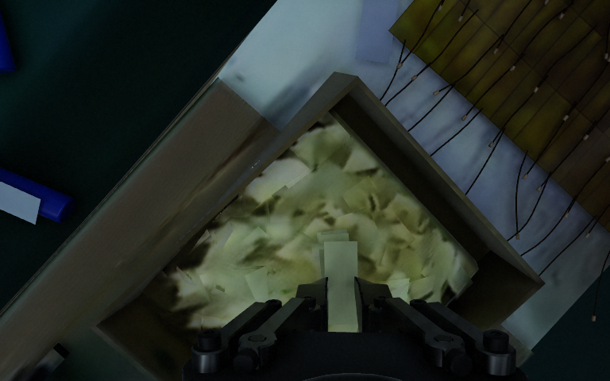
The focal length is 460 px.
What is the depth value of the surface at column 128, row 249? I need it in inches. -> 11.9
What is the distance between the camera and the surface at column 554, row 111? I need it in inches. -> 12.5
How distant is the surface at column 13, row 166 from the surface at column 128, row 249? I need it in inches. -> 4.3
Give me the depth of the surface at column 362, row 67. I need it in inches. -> 12.1
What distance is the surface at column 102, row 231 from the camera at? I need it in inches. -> 11.8
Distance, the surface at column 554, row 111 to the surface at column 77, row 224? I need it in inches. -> 13.7
